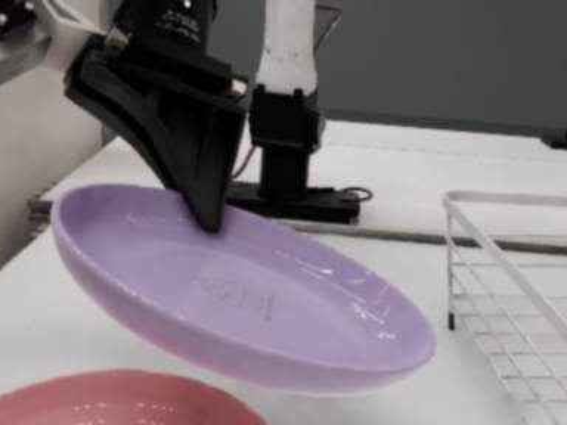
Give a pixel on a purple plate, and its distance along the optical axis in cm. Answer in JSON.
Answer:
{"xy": [315, 312], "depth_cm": 35.0}

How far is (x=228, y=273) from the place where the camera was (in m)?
0.36

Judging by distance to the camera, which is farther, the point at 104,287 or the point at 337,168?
the point at 337,168

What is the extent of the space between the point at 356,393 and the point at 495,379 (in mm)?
274

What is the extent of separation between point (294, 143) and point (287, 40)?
121 mm

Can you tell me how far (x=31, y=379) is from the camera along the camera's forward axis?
45.0cm

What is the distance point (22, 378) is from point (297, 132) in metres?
0.41

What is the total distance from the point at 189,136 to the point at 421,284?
0.34 m

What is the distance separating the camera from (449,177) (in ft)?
3.38

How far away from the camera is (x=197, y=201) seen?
398mm

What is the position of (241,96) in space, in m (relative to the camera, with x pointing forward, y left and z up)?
(0.411, 0.027, 0.074)

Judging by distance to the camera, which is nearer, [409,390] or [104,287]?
[104,287]

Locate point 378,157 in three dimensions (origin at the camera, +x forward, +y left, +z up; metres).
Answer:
(1.125, -0.168, 0.098)

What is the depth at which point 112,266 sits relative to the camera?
1.011 feet

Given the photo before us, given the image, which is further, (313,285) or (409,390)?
(409,390)

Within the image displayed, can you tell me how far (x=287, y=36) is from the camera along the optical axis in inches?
27.95

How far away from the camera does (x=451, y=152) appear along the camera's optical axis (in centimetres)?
121.5

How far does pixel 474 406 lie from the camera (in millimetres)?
456
